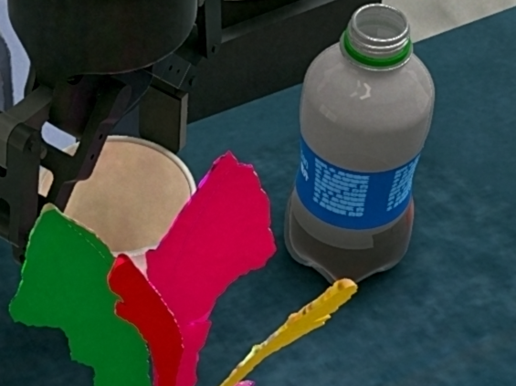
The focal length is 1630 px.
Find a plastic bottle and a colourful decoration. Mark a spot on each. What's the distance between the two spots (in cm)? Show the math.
Plastic bottle: at (360, 142), depth ≈ 72.4 cm
Colourful decoration: at (204, 231), depth ≈ 65.7 cm
Gap in the image plane ≈ 7.8 cm
Depth gap = 72.4 − 65.7 = 6.7 cm
Total distance = √(gap in the image plane² + depth gap²) = √(7.8² + 6.7²) = 10.3 cm
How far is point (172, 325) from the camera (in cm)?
62.2
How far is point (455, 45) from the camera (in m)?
0.93
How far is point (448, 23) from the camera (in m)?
2.06
